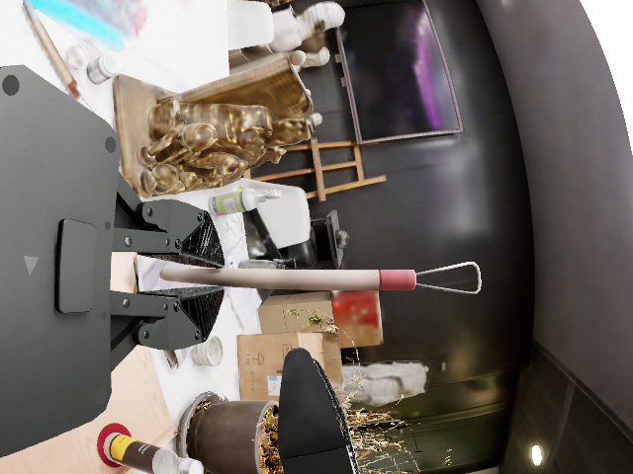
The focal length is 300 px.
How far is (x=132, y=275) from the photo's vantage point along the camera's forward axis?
0.54 m

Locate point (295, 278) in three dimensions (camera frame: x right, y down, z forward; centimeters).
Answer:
(-1.3, 2.5, 18.0)

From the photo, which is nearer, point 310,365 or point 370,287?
point 310,365

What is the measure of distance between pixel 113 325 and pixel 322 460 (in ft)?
0.31

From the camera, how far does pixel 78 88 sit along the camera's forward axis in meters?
0.39

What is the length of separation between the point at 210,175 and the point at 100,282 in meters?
0.86

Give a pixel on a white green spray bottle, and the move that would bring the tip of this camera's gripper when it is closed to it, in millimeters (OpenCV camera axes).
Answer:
(230, 199), offset (-189, -138, 684)

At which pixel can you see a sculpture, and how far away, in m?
[246, 125], 0.698 m

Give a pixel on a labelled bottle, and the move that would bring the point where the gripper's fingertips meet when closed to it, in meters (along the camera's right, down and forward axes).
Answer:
[145,457], offset (-0.200, 0.317, 0.138)

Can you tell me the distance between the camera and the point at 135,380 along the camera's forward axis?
484 mm

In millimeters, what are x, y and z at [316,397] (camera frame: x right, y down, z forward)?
(0, 67, 115)

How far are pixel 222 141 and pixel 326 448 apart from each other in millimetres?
705

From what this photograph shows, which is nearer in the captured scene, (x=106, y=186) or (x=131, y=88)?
(x=106, y=186)

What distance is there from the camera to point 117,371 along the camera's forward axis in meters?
0.44

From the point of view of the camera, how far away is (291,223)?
1.98 meters

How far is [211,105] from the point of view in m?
0.66

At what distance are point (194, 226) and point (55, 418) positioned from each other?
110 millimetres

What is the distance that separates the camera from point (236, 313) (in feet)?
3.20

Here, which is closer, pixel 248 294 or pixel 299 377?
pixel 299 377

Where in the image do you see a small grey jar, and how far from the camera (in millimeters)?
[95, 74], 423 millimeters

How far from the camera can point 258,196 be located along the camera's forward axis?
2.808ft
